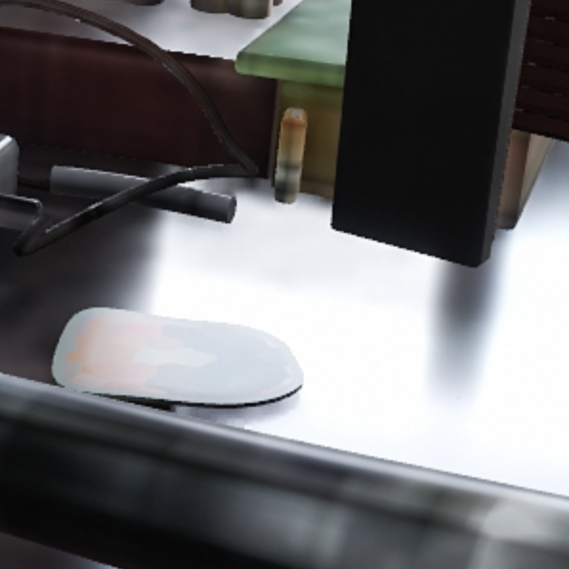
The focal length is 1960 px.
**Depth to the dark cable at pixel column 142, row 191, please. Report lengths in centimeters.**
Approximately 53.9 cm.

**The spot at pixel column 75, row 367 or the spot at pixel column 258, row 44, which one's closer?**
The spot at pixel column 75, row 367.

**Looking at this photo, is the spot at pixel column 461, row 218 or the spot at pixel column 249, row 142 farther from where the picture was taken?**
The spot at pixel column 249, row 142.

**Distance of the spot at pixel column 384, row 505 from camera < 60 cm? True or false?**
True.

